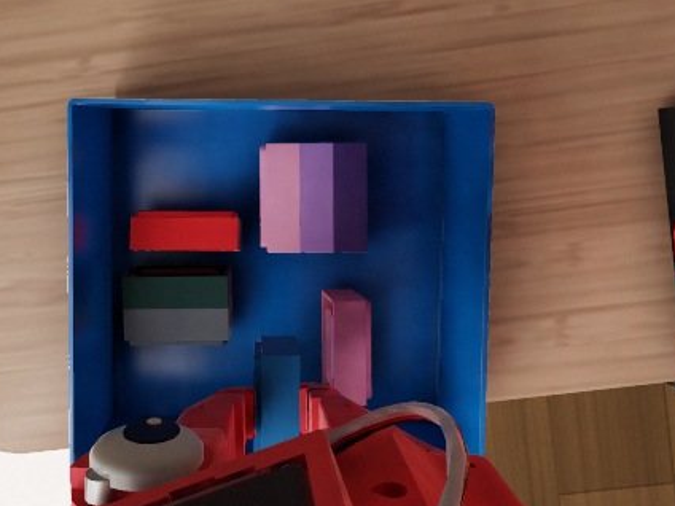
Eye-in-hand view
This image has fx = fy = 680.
In this photo, of point (296,409) and the pink toy brick @ (341,338), the one closer to the camera is point (296,409).
The distance from the camera to the red toy brick @ (182,223) comes out to 0.19 m.
Point (210,199) sits 0.21 m from the camera.
The red toy brick @ (182,223) and the pink toy brick @ (341,338) are 0.06 m apart.
By my estimate, point (626,498) is 1.08 m from the camera.
Measured from the camera, point (11,384) is 0.22 m away.
